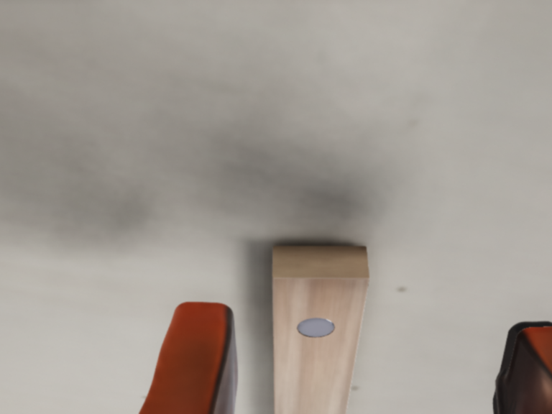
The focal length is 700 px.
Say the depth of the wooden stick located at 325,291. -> 12.9 cm.
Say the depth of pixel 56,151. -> 11.3 cm.
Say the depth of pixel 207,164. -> 11.5 cm.
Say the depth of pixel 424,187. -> 11.8 cm.
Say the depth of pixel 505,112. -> 10.5 cm.
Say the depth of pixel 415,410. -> 18.6 cm.
